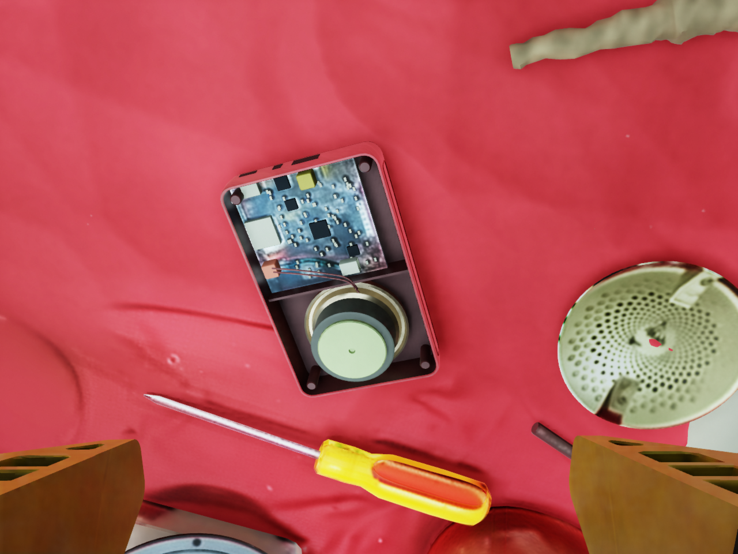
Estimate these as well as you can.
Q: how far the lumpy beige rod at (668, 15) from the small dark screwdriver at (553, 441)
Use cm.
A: 20.3 cm
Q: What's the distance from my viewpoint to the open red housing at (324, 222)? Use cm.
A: 28.1 cm
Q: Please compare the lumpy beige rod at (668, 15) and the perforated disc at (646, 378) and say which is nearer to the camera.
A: the lumpy beige rod
